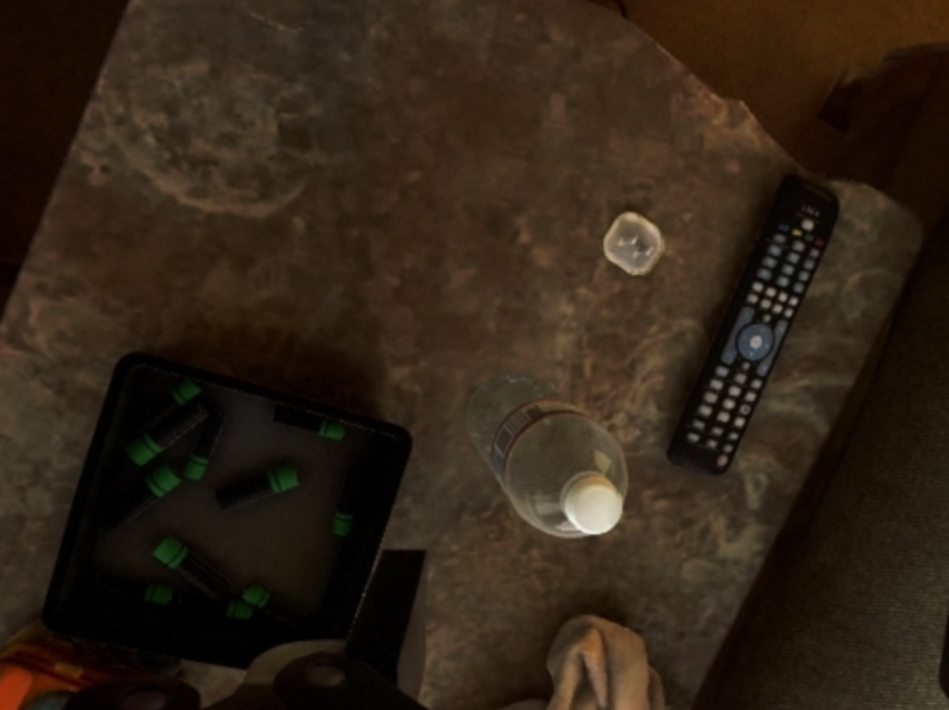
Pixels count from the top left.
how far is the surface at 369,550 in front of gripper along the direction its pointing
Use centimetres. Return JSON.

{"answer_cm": 39.7}

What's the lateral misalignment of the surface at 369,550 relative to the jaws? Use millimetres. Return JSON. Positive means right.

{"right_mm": -122}

